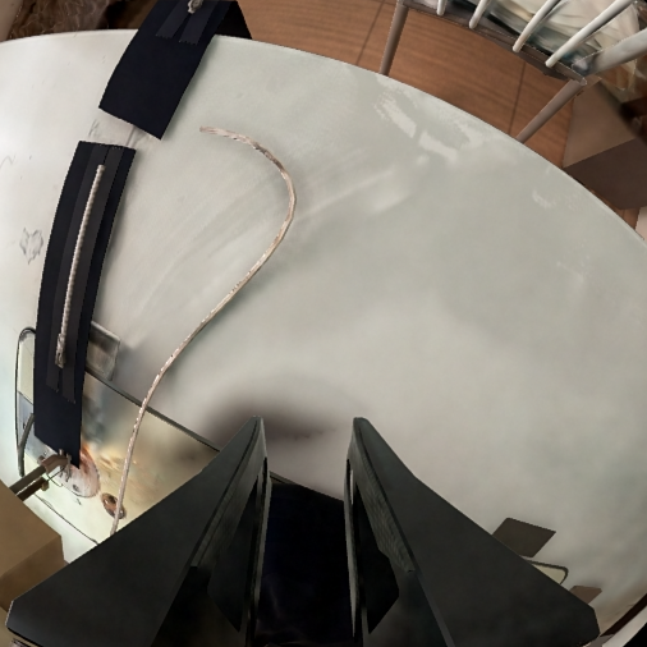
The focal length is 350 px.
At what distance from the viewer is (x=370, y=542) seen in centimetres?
7.6

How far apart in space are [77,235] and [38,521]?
0.580ft

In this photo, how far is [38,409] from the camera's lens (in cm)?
20.2

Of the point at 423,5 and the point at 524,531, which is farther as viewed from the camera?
the point at 423,5

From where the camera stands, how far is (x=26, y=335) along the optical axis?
194 millimetres

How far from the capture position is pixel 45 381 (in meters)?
0.20

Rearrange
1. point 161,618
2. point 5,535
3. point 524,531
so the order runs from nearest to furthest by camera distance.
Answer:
1. point 161,618
2. point 5,535
3. point 524,531

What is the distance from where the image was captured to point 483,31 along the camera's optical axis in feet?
1.39

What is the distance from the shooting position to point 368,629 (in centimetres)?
5.9

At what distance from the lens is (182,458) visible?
0.638ft

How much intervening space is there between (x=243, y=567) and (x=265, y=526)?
15mm

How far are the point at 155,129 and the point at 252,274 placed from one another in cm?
10.6

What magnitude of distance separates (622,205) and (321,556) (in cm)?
129.6

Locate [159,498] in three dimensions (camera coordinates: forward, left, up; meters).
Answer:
(0.204, 0.116, -0.124)

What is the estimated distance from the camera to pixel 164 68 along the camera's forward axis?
152 millimetres

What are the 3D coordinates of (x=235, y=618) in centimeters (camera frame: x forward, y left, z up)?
(6.0, 2.0, -7.1)

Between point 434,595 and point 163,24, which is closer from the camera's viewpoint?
point 434,595
